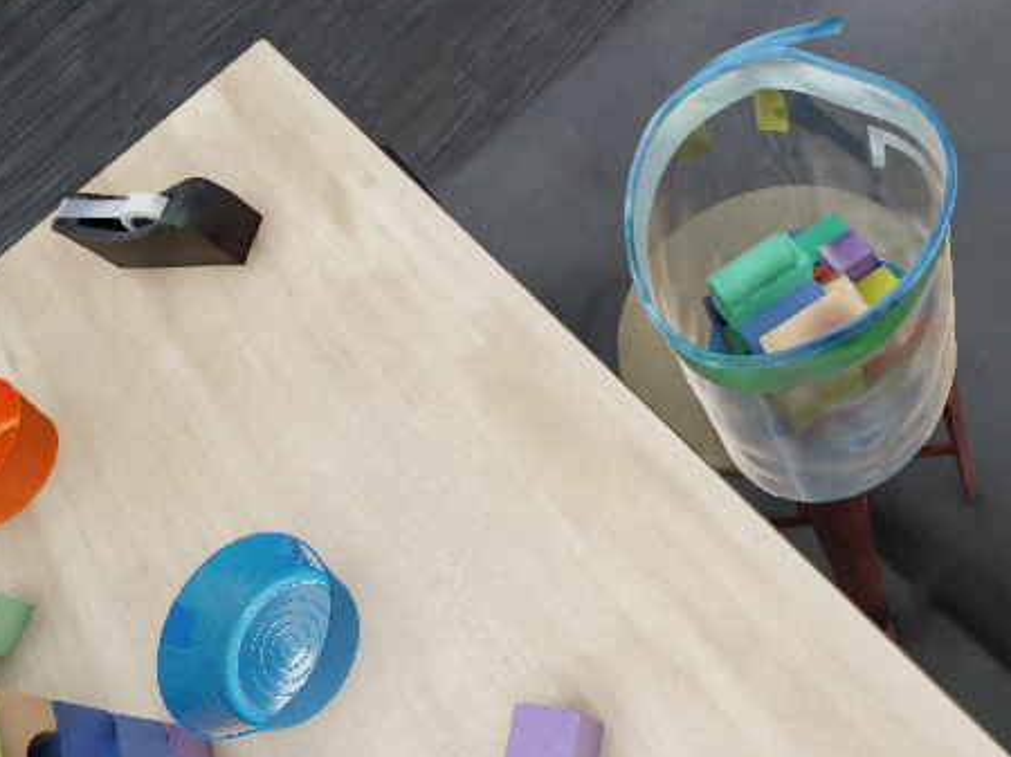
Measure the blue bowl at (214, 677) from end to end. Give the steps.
Actual size: about 12.1 cm
Endpoints: (175, 722), (330, 568)
Size in pixels = sqrt((330 - 175)^2 + (722 - 568)^2) = 218 px
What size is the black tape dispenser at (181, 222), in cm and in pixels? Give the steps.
Actual size: about 17.2 cm
Endpoints: (49, 228), (262, 219)
Size in pixels = sqrt((262 - 49)^2 + (228 - 219)^2) = 213 px
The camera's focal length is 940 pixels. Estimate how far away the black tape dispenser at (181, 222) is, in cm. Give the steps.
Depth = focal length * actual size / size in pixels = 940 * 17.2 / 213 = 75.9 cm
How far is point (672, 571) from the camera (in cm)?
53.6
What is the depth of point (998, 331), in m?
1.604
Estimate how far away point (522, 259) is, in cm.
201.4
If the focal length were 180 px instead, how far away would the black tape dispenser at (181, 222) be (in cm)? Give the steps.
Depth = focal length * actual size / size in pixels = 180 * 17.2 / 213 = 14.5 cm
